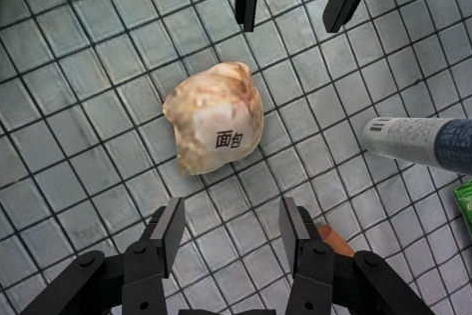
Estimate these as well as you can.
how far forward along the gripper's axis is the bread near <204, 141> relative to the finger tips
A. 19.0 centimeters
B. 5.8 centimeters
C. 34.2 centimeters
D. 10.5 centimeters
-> D
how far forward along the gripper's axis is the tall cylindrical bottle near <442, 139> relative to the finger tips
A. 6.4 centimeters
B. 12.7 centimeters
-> A
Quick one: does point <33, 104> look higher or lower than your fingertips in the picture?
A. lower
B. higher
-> B
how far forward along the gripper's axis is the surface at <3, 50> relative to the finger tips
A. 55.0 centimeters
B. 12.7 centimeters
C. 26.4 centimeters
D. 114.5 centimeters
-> B
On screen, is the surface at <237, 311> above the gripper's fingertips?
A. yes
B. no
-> B
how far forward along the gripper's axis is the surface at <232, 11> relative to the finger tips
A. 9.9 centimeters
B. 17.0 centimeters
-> B
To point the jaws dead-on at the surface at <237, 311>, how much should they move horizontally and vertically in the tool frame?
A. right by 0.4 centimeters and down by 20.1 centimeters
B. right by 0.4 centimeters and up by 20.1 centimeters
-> A
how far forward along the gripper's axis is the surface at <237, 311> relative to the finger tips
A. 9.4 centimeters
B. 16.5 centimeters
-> A
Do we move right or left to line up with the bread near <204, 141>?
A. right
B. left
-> B
